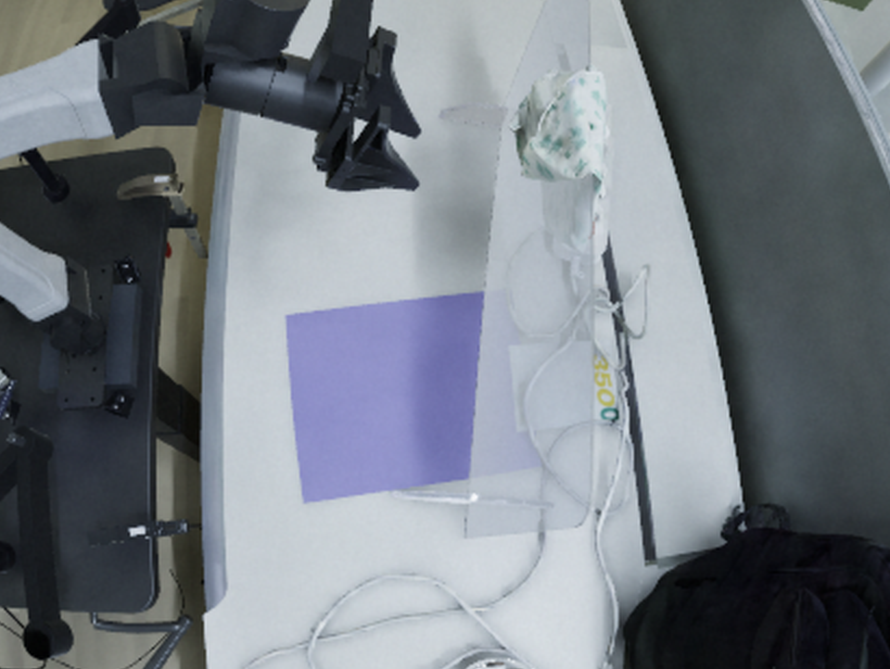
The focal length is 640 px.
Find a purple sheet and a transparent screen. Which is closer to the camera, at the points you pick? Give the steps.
Purple sheet: at (389, 383), depth ≈ 84.7 cm
Transparent screen: at (545, 272), depth ≈ 61.1 cm
Comparison: 61.1 < 84.7
Answer: transparent screen
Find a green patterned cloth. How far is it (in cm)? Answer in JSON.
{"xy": [565, 127], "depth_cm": 53.8}
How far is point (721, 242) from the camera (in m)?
0.97
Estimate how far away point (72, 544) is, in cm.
70.9
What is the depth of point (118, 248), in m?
0.84
